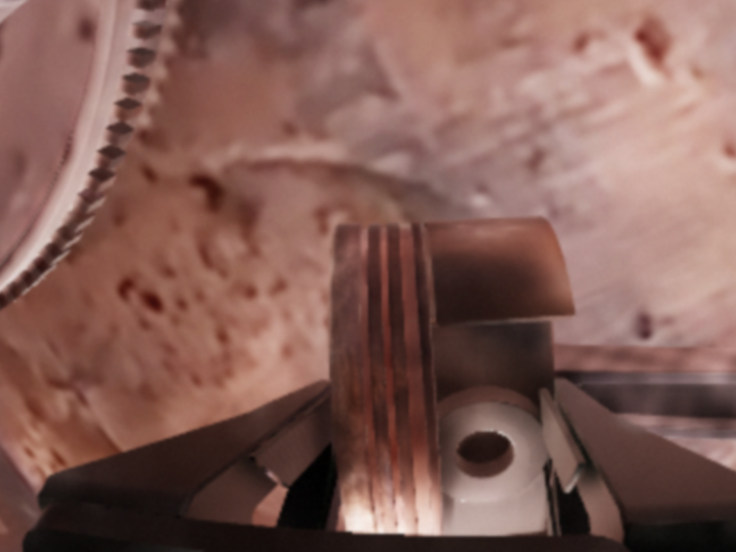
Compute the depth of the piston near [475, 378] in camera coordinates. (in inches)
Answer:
Looks like 5.7 in.
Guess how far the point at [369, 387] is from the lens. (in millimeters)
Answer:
The depth is 138 mm.
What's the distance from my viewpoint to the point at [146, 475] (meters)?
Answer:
The point at [146, 475] sits about 0.098 m away.
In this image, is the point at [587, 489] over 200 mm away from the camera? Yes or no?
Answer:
no
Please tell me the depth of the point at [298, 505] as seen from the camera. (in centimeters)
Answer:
Close to 14.9 cm.
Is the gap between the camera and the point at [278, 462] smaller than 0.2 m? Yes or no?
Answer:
yes
